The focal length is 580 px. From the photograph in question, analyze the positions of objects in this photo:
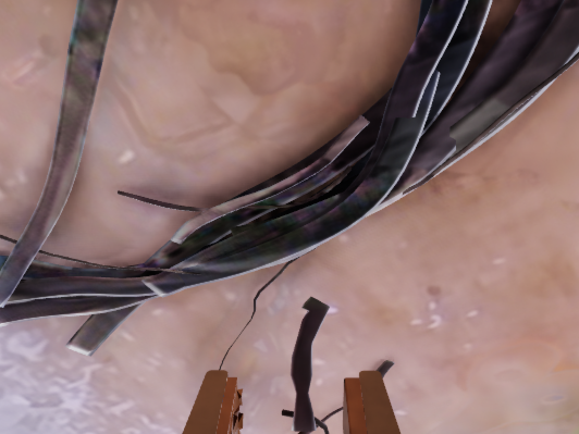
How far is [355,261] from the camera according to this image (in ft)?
0.771

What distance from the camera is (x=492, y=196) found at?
0.212 meters

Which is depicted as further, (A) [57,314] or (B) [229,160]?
(A) [57,314]

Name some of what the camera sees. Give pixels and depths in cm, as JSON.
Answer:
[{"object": "long dark strip", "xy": [94, 31], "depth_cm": 17.3}]

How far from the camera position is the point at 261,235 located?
200 mm

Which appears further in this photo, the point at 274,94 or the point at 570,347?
the point at 570,347

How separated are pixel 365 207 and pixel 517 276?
0.094 m

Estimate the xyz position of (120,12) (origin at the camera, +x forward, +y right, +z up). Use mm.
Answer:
(170, -49, 59)

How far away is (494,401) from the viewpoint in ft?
0.984

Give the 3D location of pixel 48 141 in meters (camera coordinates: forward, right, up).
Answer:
(0.200, -0.082, 0.026)

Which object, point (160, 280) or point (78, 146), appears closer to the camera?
point (78, 146)

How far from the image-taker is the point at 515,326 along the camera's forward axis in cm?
26.0

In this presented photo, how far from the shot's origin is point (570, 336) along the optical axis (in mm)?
264

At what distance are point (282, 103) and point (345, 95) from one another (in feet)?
0.068

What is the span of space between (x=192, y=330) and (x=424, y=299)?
105 millimetres

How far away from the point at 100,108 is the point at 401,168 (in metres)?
0.099

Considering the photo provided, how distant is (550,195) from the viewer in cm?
21.1

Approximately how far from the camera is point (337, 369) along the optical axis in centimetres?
28.3
